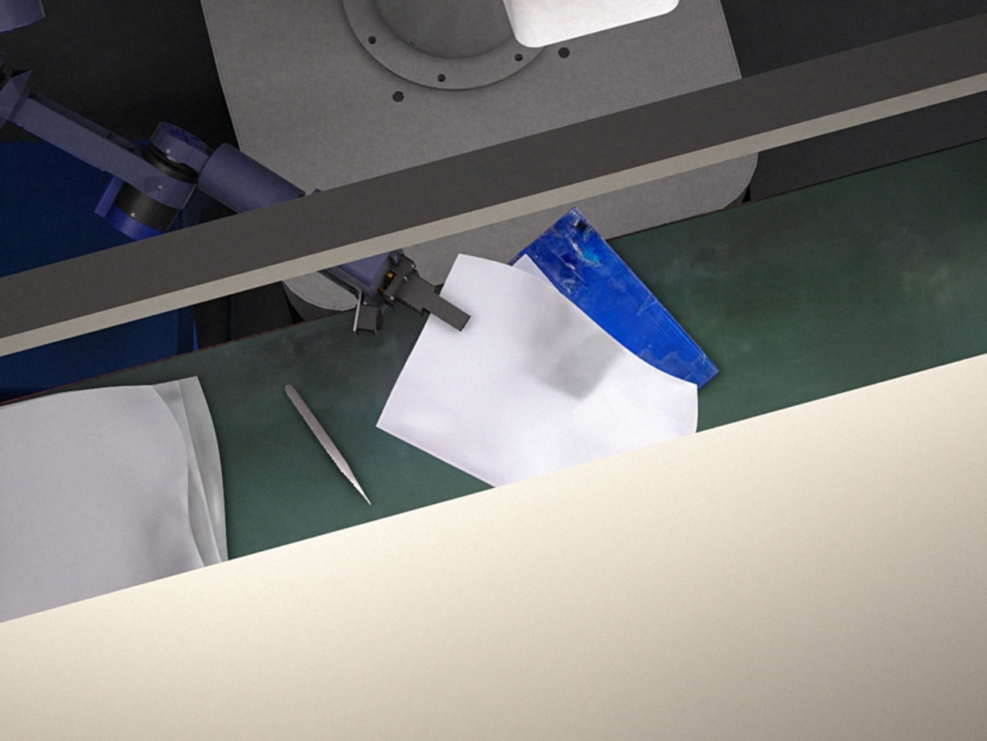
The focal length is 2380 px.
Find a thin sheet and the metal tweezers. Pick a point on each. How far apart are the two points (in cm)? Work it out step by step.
Thin sheet: at (205, 430), depth: about 217.1 cm
Metal tweezers: at (299, 402), depth: about 217.8 cm
Difference in the image plane: about 8.9 cm
Depth difference = 217.8 - 217.1 = 0.7 cm
Straight-line distance = sqrt(difference in the image plane^2 + depth difference^2) = sqrt(8.9^2 + 0.7^2) = 8.9 cm
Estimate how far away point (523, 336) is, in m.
2.037
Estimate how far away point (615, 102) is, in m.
2.591
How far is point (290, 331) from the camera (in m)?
2.193
